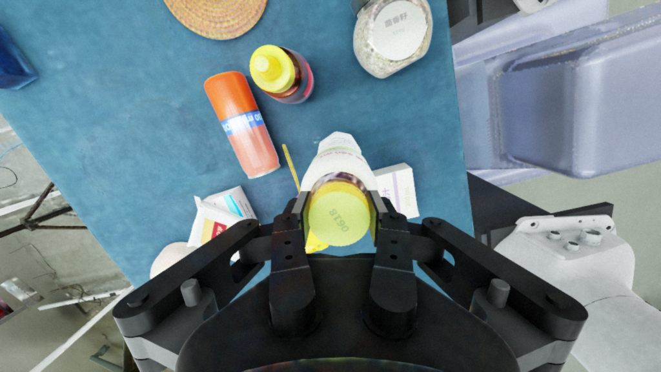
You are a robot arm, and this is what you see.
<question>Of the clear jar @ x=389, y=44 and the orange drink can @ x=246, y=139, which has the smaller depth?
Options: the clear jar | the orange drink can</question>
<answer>the clear jar</answer>
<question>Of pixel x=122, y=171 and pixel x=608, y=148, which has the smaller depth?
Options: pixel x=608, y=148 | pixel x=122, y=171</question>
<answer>pixel x=608, y=148</answer>
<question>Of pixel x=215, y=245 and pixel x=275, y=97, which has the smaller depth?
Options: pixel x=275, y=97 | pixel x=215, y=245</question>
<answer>pixel x=215, y=245</answer>
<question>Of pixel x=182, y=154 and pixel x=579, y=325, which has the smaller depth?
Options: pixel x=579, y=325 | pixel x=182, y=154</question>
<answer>pixel x=579, y=325</answer>
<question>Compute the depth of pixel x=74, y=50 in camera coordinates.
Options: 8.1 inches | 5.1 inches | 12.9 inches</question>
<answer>12.9 inches</answer>
